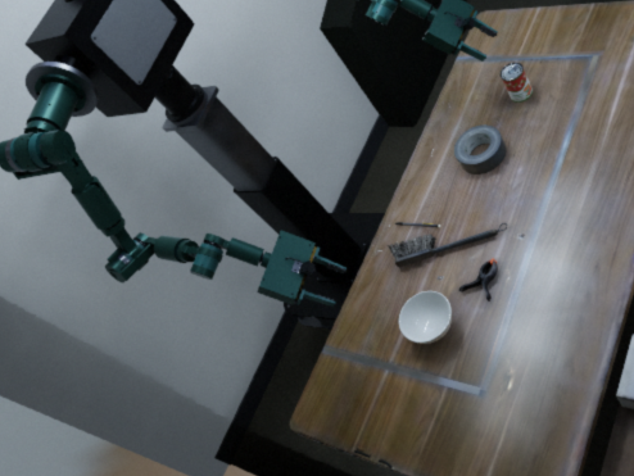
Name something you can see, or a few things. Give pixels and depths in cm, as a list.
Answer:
- brush (406, 255): 188.0 cm
- duct tape roll (489, 164): 190.6 cm
- white bowl (416, 318): 177.1 cm

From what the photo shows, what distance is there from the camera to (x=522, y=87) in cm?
195.4

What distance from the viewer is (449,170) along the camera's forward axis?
200.8 centimetres

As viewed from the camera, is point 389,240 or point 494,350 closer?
point 494,350

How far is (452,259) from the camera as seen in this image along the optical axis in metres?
1.84

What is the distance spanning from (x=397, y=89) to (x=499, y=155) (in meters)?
1.47

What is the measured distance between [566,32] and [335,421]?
52.29 inches

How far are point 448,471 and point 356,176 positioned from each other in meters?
2.02

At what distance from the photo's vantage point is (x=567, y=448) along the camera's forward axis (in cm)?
143.6

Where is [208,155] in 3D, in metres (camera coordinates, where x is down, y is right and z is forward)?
(-0.252, -0.332, 2.139)

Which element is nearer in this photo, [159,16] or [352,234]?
[159,16]

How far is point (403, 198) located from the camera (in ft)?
6.71

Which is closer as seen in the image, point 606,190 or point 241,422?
point 606,190

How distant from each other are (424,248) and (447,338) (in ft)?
0.88

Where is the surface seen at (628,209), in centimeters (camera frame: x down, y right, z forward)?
(-6.8, 75.4, 164.5)

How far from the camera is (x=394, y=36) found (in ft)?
10.57

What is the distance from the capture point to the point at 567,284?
162.7cm

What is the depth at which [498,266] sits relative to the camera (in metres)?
1.75
